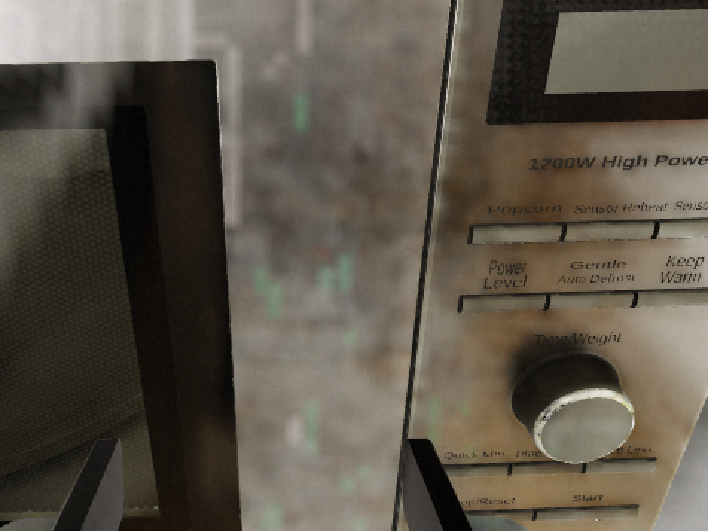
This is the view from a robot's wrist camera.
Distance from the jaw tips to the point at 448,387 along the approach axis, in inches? Approx. 0.5 inches.
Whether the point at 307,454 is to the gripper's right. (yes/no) Yes.
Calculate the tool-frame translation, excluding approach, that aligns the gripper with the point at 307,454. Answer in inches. Shift 0.5 inches to the right and 0.4 inches down.
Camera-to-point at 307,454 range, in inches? I'd estimate 7.6 inches.
